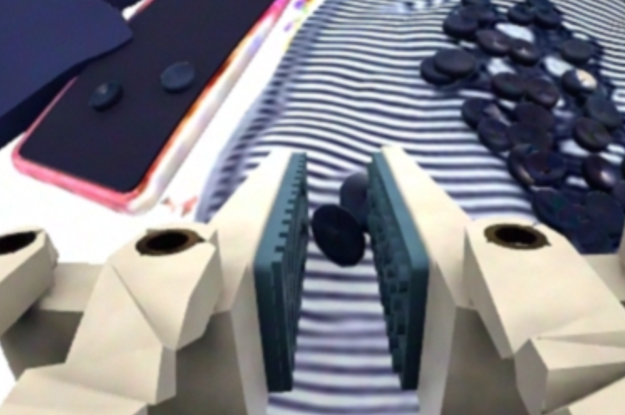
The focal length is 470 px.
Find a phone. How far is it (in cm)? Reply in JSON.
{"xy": [84, 161], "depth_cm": 14.7}
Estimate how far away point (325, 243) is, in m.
0.101
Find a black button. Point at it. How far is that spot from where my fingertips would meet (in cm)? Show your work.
Where the fingertips would meet: pixel (337, 195), depth ~ 10.1 cm
Black button: pixel (346, 236), depth ~ 10.3 cm
Forward = object depth - fingertip depth = 10.3 - 10.1 = 0.2 cm
Right of the fingertips ~ 0.2 cm
Down from the fingertips ~ 0.9 cm
Total distance = sqrt(forward**2 + right**2 + down**2) = sqrt(0.2**2 + 0.2**2 + 0.9**2) = 0.9 cm
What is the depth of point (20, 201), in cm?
15.2
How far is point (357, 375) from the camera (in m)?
0.106
